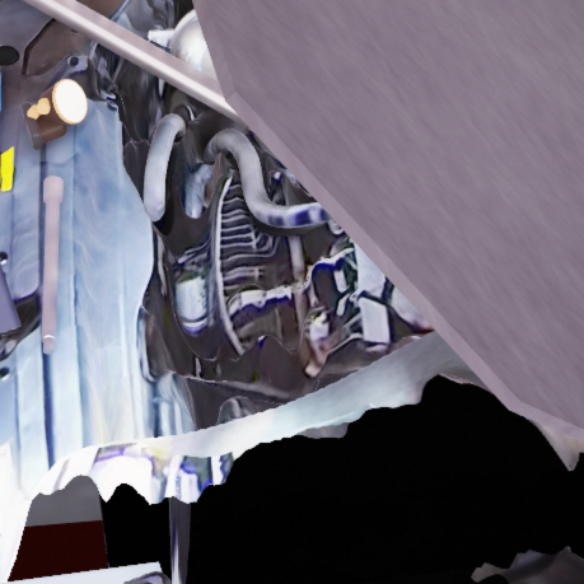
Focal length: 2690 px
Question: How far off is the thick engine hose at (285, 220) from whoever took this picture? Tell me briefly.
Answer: Depth: 10.5 ft.

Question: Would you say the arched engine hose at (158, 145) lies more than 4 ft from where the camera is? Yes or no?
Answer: yes

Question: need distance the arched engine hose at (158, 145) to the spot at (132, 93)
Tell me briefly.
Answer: Around 0.5 ft.

